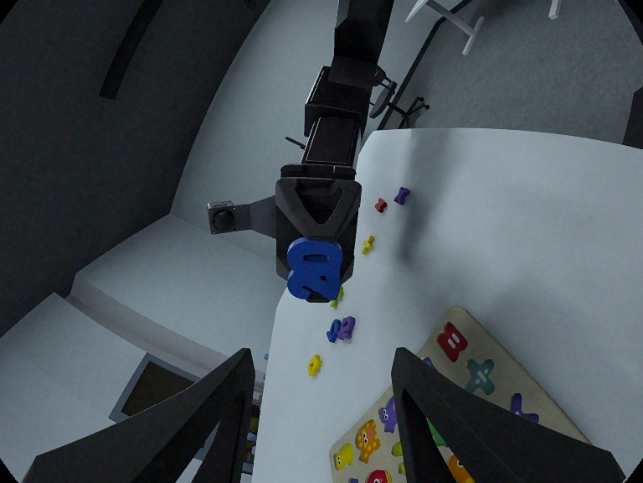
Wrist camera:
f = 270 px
[request] Pixel <552, 185> within 40 centimetres of the fingers' ends?
[reply] yes
[request] Operator question: is pixel <515, 261> on the right of the gripper?
[reply] yes
[request] how to center the jaws on pixel <303, 392>? left or right, up or down, how much
[centimetres] Count left and down as positive.
[reply] [+3.2, +31.9]
